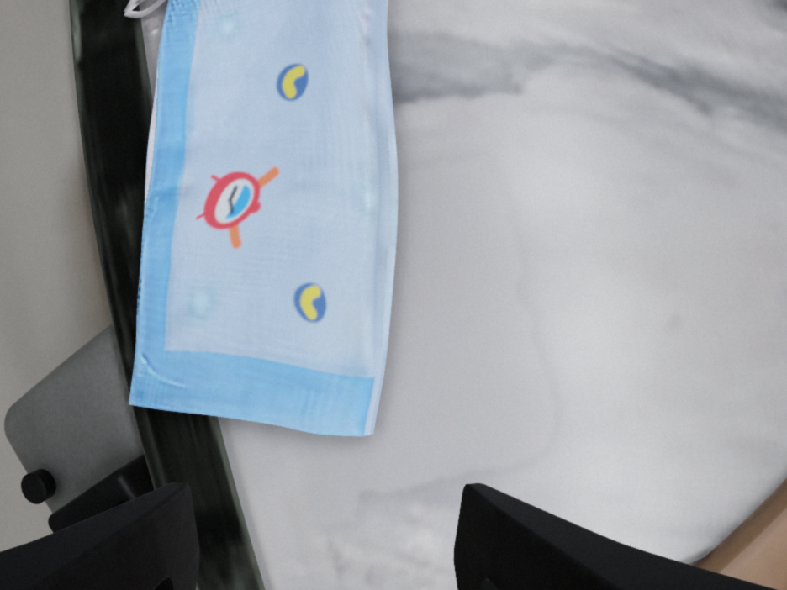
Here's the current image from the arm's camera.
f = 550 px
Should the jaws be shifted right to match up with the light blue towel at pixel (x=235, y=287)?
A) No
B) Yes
A
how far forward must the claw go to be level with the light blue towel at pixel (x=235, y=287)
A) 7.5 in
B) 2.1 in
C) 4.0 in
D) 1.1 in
A
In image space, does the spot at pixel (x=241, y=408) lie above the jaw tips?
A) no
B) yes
B
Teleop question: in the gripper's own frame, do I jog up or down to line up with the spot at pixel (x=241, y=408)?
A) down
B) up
A
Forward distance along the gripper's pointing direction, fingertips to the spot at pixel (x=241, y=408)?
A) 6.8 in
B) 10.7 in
A
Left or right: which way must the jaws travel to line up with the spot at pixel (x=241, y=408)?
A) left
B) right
A
